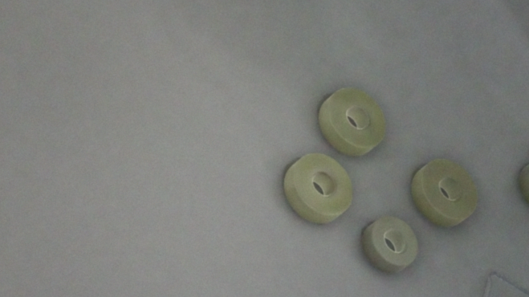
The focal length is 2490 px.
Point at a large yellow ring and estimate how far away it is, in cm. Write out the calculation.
Location: (319, 170)
Endpoints: (293, 163), (342, 212)
Span in the image = √((342 - 293)² + (212 - 163)²) = 69 px
Actual span ≈ 5.9 cm
Distance = focal length × actual span / span in the image = 2490 × 5.9 / 69 = 212.9 cm
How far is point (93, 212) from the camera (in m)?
2.038
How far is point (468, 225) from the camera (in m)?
2.232
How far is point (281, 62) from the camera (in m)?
2.206
